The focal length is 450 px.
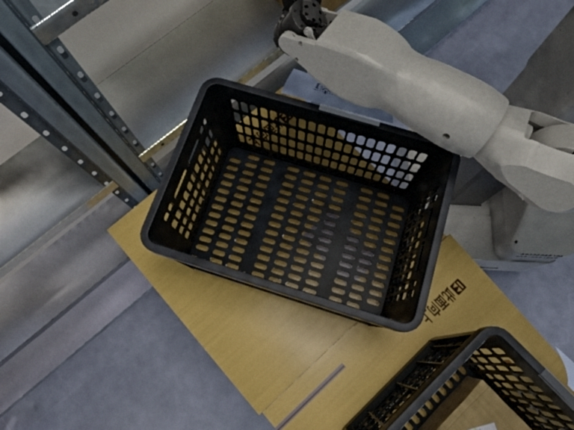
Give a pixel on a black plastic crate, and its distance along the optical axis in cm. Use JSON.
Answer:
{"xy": [400, 316], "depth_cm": 77.2}

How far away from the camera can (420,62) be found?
623 mm

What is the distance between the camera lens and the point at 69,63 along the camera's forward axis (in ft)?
2.057

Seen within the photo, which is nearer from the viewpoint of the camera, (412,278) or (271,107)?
(412,278)

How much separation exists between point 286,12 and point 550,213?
1.078 metres

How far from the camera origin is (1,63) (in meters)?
0.547

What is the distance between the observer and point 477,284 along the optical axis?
0.967m

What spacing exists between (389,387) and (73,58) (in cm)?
80.5

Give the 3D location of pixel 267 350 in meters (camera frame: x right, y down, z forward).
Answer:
(-0.042, 0.285, 0.937)

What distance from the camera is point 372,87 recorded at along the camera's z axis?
0.641 m

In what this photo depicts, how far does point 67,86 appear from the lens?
64.8 cm

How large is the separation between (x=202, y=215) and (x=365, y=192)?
36.5cm

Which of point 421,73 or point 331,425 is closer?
point 421,73

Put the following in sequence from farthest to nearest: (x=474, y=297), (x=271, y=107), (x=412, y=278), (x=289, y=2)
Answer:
(x=474, y=297) → (x=271, y=107) → (x=412, y=278) → (x=289, y=2)

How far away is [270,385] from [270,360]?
1.96 inches

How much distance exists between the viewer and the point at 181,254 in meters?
0.727

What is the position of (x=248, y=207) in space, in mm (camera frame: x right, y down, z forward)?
(-88, -16, 1021)

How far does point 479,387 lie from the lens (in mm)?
819
